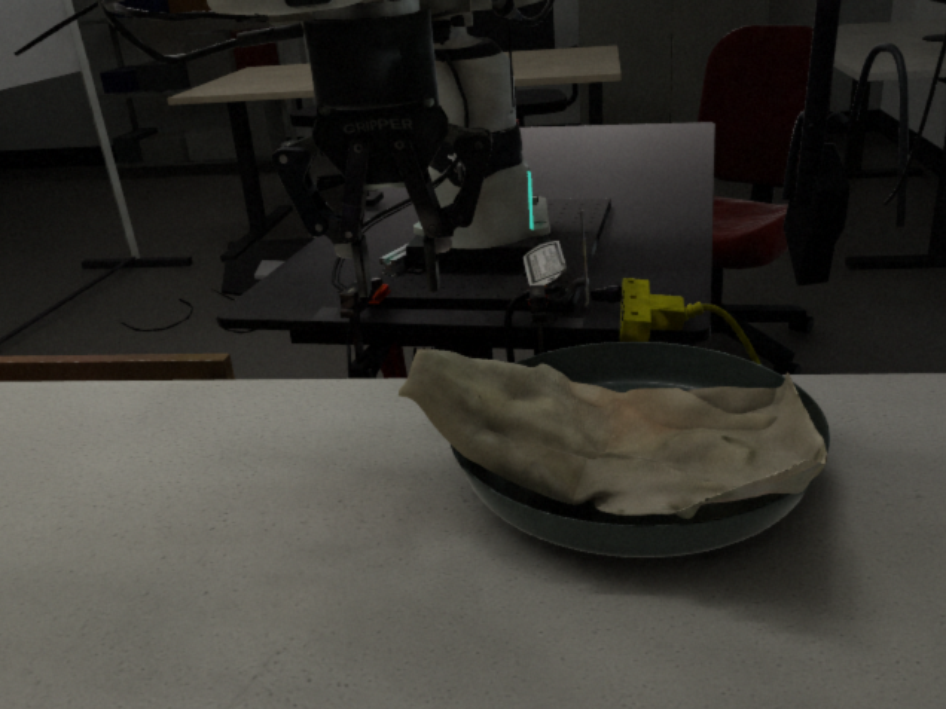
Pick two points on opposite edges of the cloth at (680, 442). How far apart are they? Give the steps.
Physical span ≈ 24.0 cm
Opposite edges: (434, 426), (826, 452)
Span in pixels = √((826 - 434)² + (452 - 426)²) = 393 px
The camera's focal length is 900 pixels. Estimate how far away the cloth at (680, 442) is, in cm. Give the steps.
Distance = focal length · physical span / span in pixels = 900 · 24.0 / 393 = 55.0 cm
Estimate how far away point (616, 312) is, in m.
1.051
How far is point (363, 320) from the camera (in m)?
1.086
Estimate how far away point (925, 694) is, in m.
0.423
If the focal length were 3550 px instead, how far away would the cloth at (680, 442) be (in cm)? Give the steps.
Distance = focal length · physical span / span in pixels = 3550 · 24.0 / 393 = 216.8 cm
